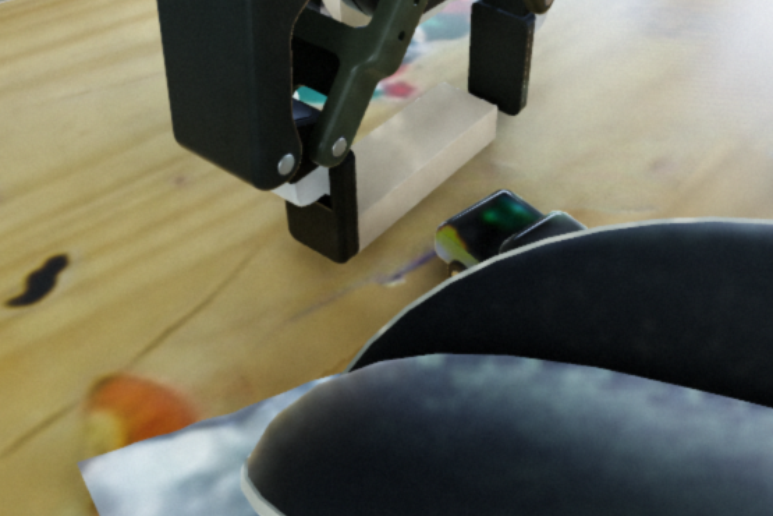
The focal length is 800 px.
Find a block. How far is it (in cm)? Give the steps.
Pixel: (387, 158)
Edges: (382, 124), (435, 188)
Size in pixels = √((435 − 382)² + (188 − 124)²) = 83 px
Real size ≈ 2.7 cm
Distance from the camera = focal length × real size ÷ size in pixels = 800 × 2.7 ÷ 83 = 26.0 cm
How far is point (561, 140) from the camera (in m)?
0.288
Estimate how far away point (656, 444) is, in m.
0.098
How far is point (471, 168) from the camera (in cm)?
27.3
